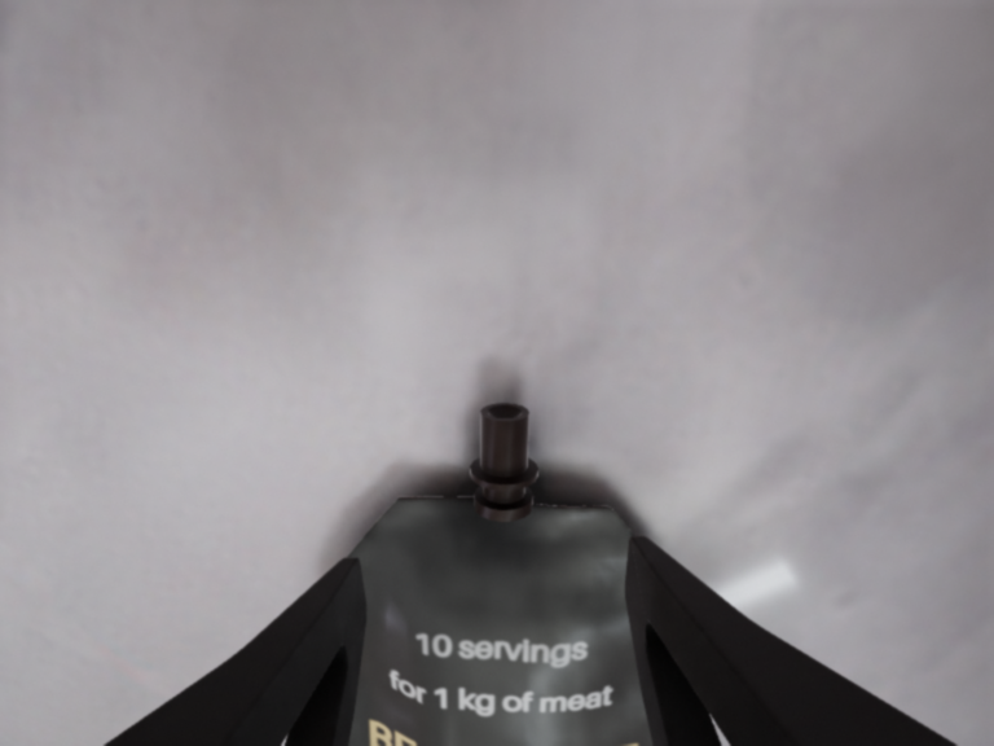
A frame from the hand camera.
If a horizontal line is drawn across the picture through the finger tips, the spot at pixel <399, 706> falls below it.
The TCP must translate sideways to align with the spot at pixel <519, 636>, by 6mm to the right.
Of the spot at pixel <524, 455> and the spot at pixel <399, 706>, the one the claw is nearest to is the spot at pixel <524, 455>.
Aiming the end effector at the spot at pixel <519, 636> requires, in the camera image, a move down.
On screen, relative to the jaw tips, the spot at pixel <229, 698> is lower.
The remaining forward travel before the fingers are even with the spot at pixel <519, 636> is 19mm.
